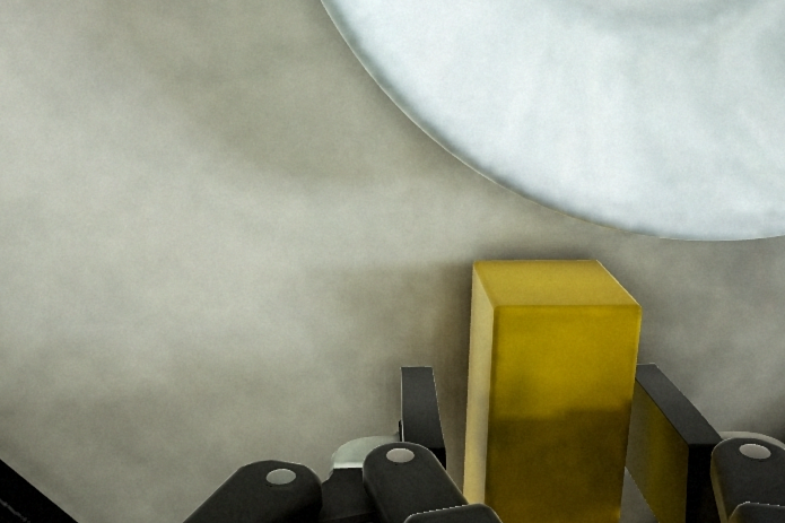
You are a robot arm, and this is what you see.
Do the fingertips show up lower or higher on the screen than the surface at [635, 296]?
lower
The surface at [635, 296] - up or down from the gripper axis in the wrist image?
up
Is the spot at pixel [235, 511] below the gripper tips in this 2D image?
yes
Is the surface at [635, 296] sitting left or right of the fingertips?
right
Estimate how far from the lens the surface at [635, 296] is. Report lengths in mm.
172
